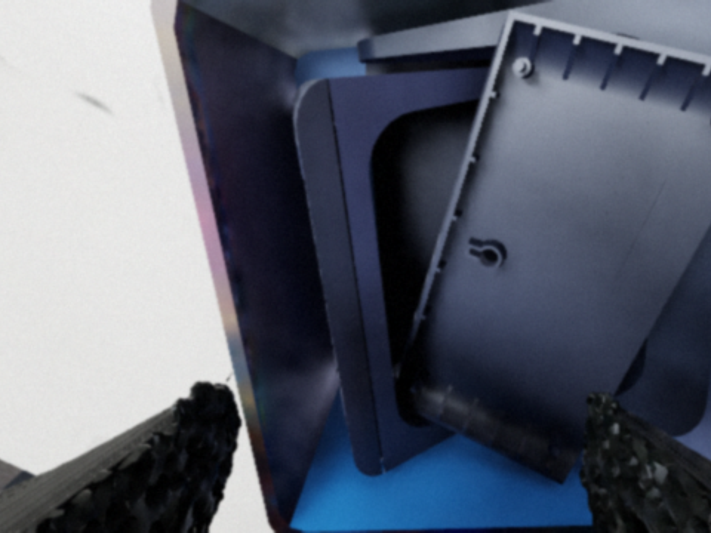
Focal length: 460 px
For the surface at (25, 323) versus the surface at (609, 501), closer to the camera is the surface at (609, 501).
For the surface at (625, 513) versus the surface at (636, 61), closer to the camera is the surface at (625, 513).
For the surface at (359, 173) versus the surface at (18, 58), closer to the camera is the surface at (359, 173).
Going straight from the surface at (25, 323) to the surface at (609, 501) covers 279 millimetres.
